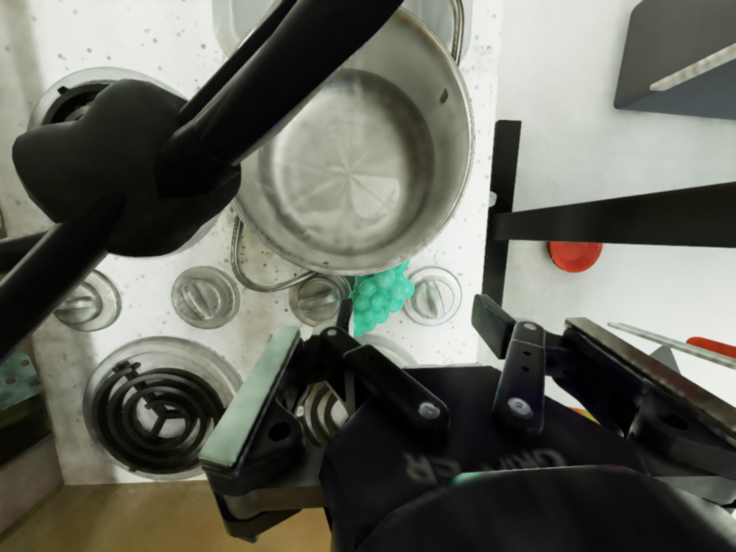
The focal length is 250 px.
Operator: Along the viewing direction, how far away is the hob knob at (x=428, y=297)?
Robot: 209mm.
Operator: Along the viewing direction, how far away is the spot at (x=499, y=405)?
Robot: 71mm.
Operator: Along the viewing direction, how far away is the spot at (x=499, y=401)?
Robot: 72mm.
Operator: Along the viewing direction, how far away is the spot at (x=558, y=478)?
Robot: 35mm.
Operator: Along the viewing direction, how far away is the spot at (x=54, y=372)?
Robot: 216mm.
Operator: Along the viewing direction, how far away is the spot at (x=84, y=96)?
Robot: 172mm.
